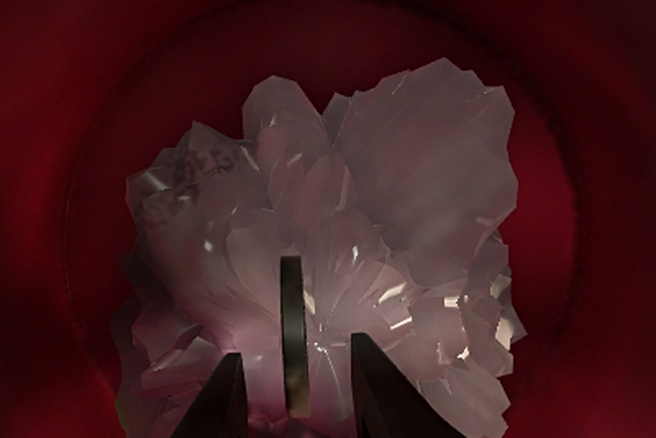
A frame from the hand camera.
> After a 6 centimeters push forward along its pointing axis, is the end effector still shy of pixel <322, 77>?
yes
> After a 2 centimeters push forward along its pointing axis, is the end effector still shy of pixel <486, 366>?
yes
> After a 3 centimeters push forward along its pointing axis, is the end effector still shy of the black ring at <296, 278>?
no
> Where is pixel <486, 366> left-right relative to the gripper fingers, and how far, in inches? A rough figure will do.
2 inches right
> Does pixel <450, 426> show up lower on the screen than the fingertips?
yes
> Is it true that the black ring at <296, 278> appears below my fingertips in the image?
no
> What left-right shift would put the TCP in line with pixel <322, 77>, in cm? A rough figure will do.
1 centimeter right
